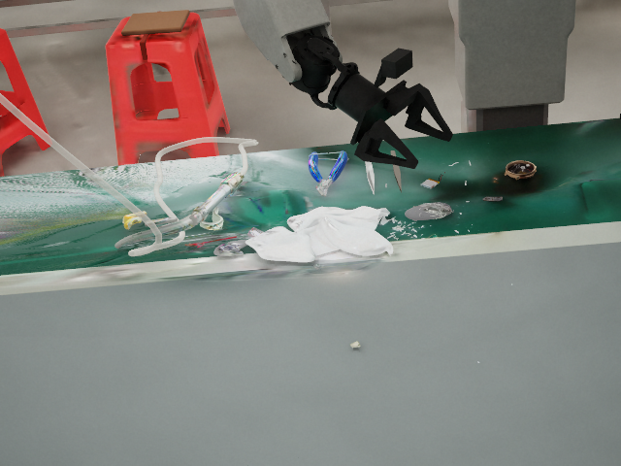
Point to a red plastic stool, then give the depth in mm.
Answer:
(140, 130), 3060 mm

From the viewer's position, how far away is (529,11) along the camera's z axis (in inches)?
58.79

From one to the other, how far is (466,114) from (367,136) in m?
0.677

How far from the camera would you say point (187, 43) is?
2.930 m

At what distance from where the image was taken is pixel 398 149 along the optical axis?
1.279m

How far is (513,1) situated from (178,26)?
1.670m

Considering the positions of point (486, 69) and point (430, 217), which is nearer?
point (430, 217)

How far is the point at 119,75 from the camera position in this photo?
2.975 metres

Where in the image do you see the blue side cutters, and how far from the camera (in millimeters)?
[320, 180], 1434 millimeters

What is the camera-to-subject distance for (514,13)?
4.905ft

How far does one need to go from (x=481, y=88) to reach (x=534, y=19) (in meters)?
0.138

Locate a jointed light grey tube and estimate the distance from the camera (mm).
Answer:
(179, 225), 1337 mm

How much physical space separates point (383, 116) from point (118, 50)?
5.803 feet

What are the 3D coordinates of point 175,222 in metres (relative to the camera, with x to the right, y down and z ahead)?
(-0.192, -0.014, 1.339)

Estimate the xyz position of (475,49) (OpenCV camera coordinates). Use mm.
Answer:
(267, -297, 1528)

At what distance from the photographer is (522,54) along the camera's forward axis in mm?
1533

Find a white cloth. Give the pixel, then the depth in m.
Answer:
(340, 229), 1.305 m

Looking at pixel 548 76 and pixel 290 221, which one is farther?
pixel 548 76

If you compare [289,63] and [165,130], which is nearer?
[289,63]

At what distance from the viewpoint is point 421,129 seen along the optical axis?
4.493ft

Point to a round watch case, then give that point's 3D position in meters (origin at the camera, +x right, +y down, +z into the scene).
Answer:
(524,167), at (0.322, -0.098, 1.423)

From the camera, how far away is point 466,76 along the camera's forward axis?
1.558 m
